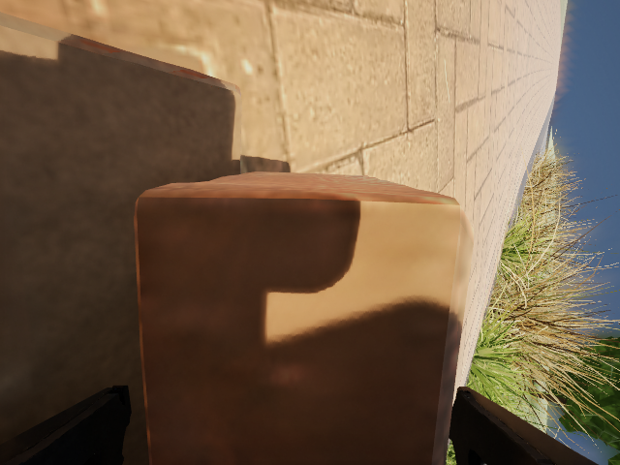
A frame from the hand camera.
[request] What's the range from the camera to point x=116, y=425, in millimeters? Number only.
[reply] 83
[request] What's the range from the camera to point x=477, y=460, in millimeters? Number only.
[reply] 79
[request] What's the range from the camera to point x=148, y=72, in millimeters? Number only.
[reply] 97
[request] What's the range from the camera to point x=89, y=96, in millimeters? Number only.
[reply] 86
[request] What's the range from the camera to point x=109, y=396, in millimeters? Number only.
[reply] 81
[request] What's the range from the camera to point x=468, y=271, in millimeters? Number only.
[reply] 53
